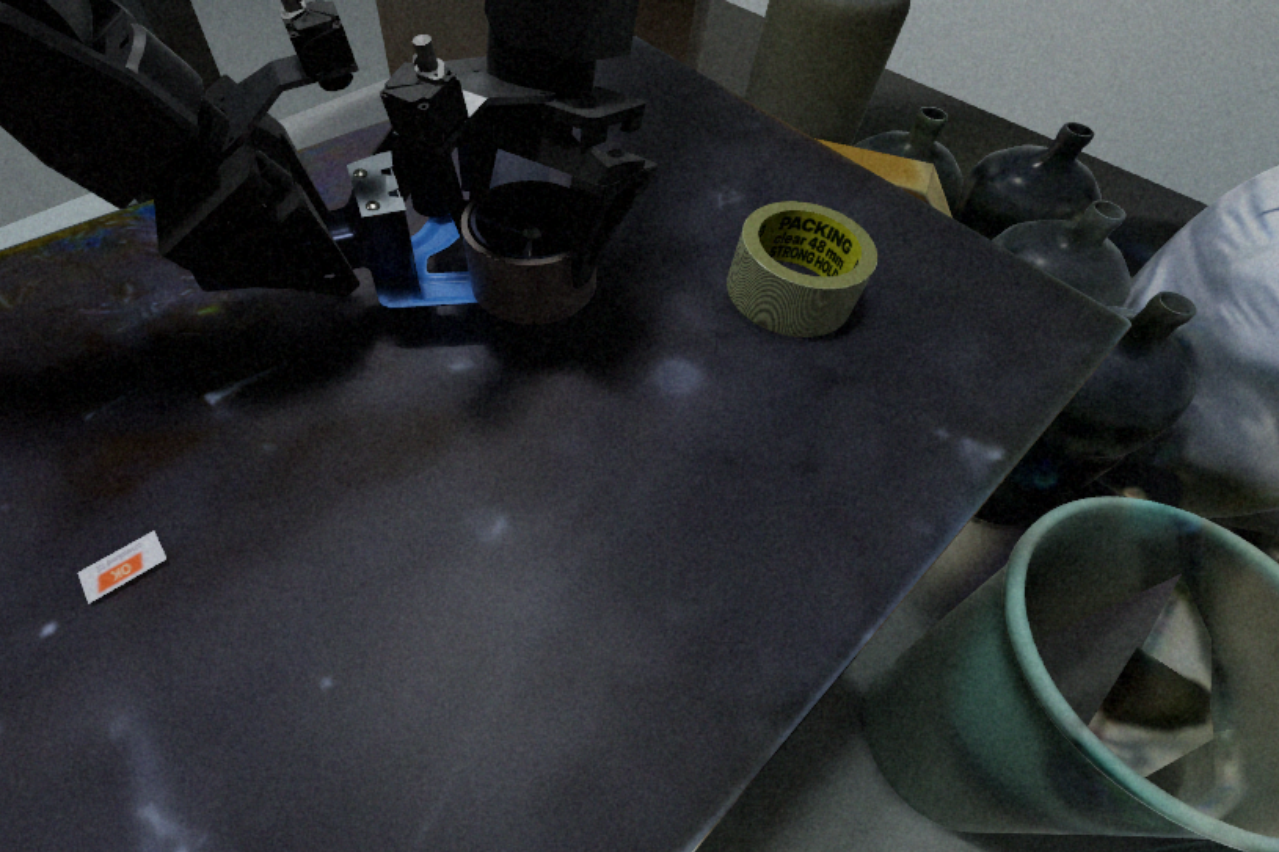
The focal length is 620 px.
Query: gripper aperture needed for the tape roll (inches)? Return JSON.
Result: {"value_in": 3.8}
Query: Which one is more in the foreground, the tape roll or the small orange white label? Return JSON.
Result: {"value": "small orange white label"}
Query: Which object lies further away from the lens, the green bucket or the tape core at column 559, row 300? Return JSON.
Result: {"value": "green bucket"}
